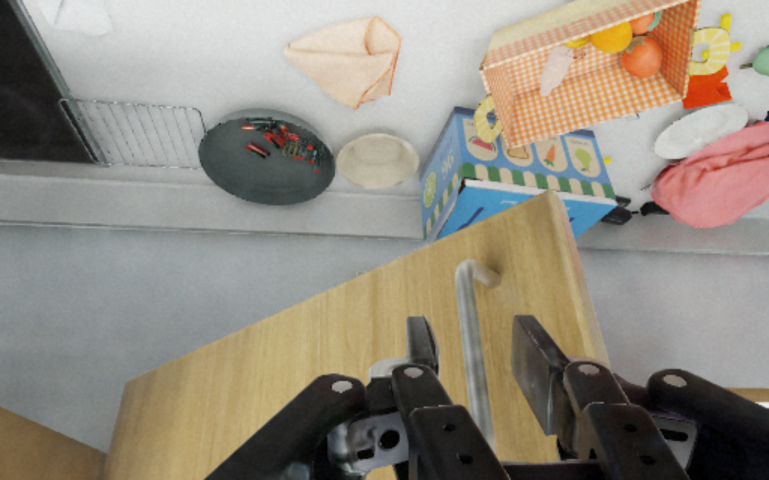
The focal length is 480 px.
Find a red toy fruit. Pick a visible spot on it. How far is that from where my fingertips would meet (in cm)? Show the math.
Where the fingertips would meet: at (468, 341), depth ≈ 16.8 cm
Red toy fruit: at (645, 59), depth ≈ 69.7 cm
Forward = object depth − fingertip depth = 69.7 − 16.8 = 52.9 cm
Right of the fingertips ≈ 35.0 cm
Down from the fingertips ≈ -29.8 cm
Straight-line distance = √(forward² + right² + down²) = √(52.9² + 35.0² + (-29.8)²) = 70.1 cm
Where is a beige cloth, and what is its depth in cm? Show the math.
Position in the image: (356, 65)
Opposite edges: (311, 79), (400, 43)
Apparent size = √((400 − 311)² + (79 − 43)²) = 96 px
True size ≈ 15.5 cm
Depth = focal length × true size ÷ apparent size = 480 × 15.5 ÷ 96 = 77.5 cm
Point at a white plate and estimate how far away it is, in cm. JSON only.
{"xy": [681, 144], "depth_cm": 93.5}
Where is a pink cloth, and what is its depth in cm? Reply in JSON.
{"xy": [730, 171], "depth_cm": 93.9}
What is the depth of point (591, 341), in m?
0.193
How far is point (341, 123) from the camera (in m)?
0.872
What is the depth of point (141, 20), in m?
0.688
